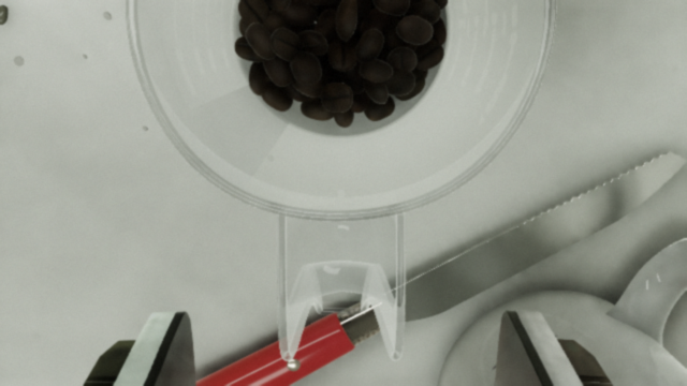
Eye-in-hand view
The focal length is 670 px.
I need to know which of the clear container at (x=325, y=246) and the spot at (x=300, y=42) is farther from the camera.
The spot at (x=300, y=42) sits farther back.
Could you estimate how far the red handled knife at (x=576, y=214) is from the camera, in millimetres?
It's 222 millimetres away.
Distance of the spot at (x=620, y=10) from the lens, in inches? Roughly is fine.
The spot at (x=620, y=10) sits about 8 inches away.
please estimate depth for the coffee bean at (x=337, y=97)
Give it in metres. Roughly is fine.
Roughly 0.20 metres.
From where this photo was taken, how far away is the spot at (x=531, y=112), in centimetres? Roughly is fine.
The spot at (x=531, y=112) sits about 22 centimetres away.
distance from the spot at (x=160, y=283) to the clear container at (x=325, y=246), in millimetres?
Looks like 103 millimetres.
